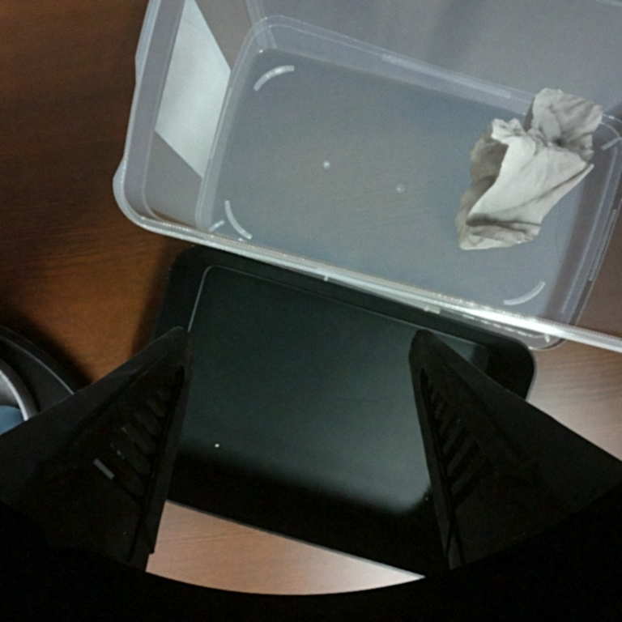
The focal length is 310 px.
Range to pixel (179, 425)?
Answer:
Roughly 10.0 centimeters.
Range to pixel (106, 463)?
Answer:
Roughly 7.2 centimeters.
Range to the white crumpled tissue at (551, 129)?
Answer:
Roughly 20.8 centimeters.
Range to pixel (459, 388)?
Answer:
Roughly 7.5 centimeters.
Range to pixel (71, 233)?
Answer:
Roughly 26.2 centimeters.
Range to pixel (176, 259)?
Answer:
Roughly 21.8 centimeters.
Which is further into the scene, pixel (104, 159) or pixel (131, 445)?
Answer:
Pixel (104, 159).
